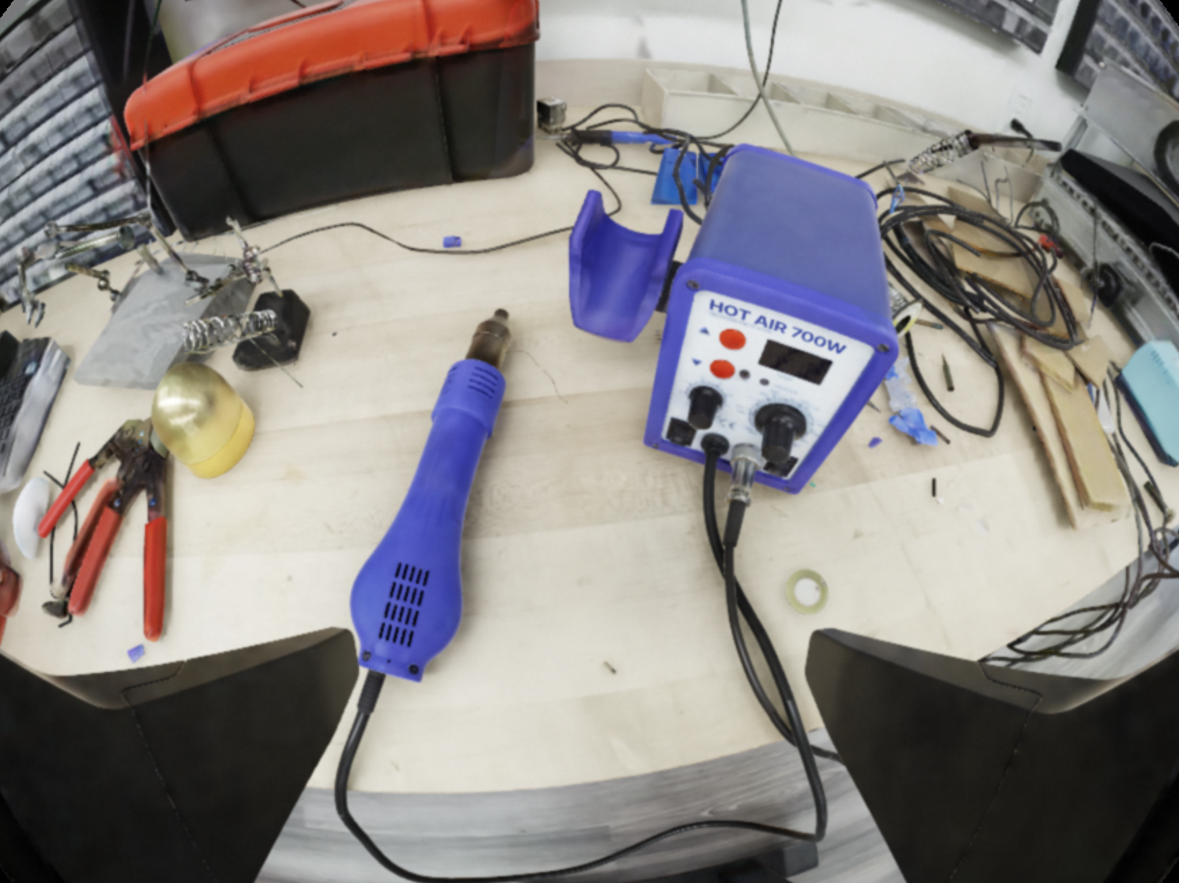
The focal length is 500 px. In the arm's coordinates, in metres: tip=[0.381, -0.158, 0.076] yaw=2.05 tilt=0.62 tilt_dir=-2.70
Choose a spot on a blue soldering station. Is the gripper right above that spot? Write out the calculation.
Blue soldering station: pixel (775, 313)
Where the gripper would land: (576, 704)
Gap right in the picture ≈ 0.079 m
Gap up in the picture ≈ 0.135 m
Picture right, in the arm's axes = (cos(yaw), sin(yaw)) = (cos(2.05), sin(2.05)) = (-0.461, 0.887)
Picture up, in the arm's axes = (-sin(yaw), cos(yaw)) = (-0.887, -0.461)
Move = gap right × picture right + gap up × picture up = 0.079 × (-0.461, 0.887) + 0.135 × (-0.887, -0.461) = (-0.156, 0.008) m
Goal = tip + move = (0.381, -0.158) + (-0.156, 0.008) = (0.225, -0.150) m
Distance to move = √((-0.156)² + 0.008²) = 0.156 m
Lined up (within 0.02 m)? 0.156 ≥ 0.02, so no
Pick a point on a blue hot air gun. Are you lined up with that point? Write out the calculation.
Blue hot air gun: pixel (404, 588)
Where the gripper would land: (576, 704)
Gap right in the picture ≈ -0.080 m
Gap up in the picture ≈ 0.047 m
Picture right, in the arm's axes = (cos(yaw), sin(yaw)) = (cos(2.05), sin(2.05)) = (-0.461, 0.887)
Picture up, in the arm's axes = (-sin(yaw), cos(yaw)) = (-0.887, -0.461)
Move = gap right × picture right + gap up × picture up = -0.080 × (-0.461, 0.887) + 0.047 × (-0.887, -0.461) = (-0.005, -0.093) m
Goal = tip + move = (0.381, -0.158) + (-0.005, -0.093) = (0.376, -0.251) m
Distance to move = √((-0.005)² + (-0.093)²) = 0.093 m
Lined up (within 0.02 m)? 0.093 ≥ 0.02, so no
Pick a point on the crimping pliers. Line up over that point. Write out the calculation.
Crimping pliers: pixel (123, 450)
Where the gripper would land: (576, 704)
Gap right in the picture ≈ -0.367 m
Gap up in the picture ≈ 0.135 m
Picture right, in the arm's axes = (cos(yaw), sin(yaw)) = (cos(2.05), sin(2.05)) = (-0.461, 0.887)
Picture up, in the arm's axes = (-sin(yaw), cos(yaw)) = (-0.887, -0.461)
Move = gap right × picture right + gap up × picture up = -0.367 × (-0.461, 0.887) + 0.135 × (-0.887, -0.461) = (0.049, -0.388) m
Goal = tip + move = (0.381, -0.158) + (0.049, -0.388) = (0.430, -0.546) m
Distance to move = √(0.049² + (-0.388)²) = 0.391 m
Lined up already (within 0.02 m)? 0.391 ≥ 0.02, so no
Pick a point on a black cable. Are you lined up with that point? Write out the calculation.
Black cable: pixel (340, 803)
Where the gripper would land: (576, 704)
Gap right in the picture ≈ -0.118 m
Gap up in the picture ≈ -0.065 m
Picture right, in the arm's axes = (cos(yaw), sin(yaw)) = (cos(2.05), sin(2.05)) = (-0.461, 0.887)
Picture up, in the arm's axes = (-sin(yaw), cos(yaw)) = (-0.887, -0.461)
Move = gap right × picture right + gap up × picture up = -0.118 × (-0.461, 0.887) + (-0.065) × (-0.887, -0.461) = (0.112, -0.075) m
Goal = tip + move = (0.381, -0.158) + (0.112, -0.075) = (0.493, -0.233) m
Distance to move = √(0.112² + (-0.075)²) = 0.135 m
Lined up (within 0.02 m)? 0.135 ≥ 0.02, so no
